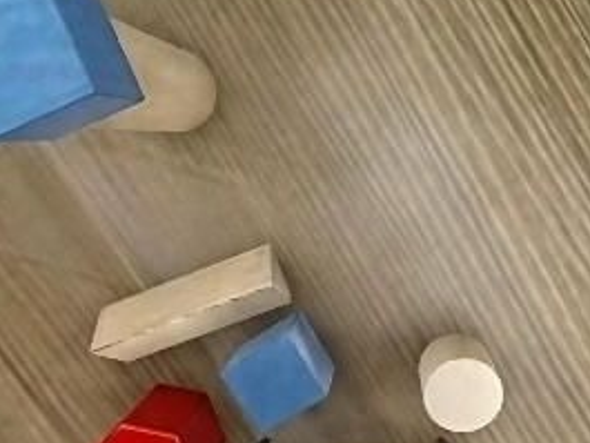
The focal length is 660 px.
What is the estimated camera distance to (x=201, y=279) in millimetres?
260

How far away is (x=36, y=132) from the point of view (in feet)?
0.509

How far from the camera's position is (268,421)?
0.237 meters

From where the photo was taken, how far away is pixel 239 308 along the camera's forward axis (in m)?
0.251

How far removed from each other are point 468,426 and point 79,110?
166 millimetres

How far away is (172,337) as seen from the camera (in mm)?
261

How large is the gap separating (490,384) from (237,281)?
101 millimetres

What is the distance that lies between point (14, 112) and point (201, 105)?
10.2 cm

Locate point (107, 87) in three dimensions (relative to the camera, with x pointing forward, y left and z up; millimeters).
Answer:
(148, 39, 28)

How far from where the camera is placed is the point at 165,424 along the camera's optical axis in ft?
0.783

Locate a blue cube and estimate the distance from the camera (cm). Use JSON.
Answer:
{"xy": [303, 375], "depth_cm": 23.3}

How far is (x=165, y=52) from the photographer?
0.206m

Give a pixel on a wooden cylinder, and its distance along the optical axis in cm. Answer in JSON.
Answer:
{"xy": [455, 379], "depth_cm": 22.7}

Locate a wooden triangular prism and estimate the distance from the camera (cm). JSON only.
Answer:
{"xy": [232, 299], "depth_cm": 24.2}

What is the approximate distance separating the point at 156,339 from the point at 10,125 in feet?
0.433

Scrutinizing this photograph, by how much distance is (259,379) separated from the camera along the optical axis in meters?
0.236

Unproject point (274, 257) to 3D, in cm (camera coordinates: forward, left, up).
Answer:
(26.0, 0.7, -1.4)
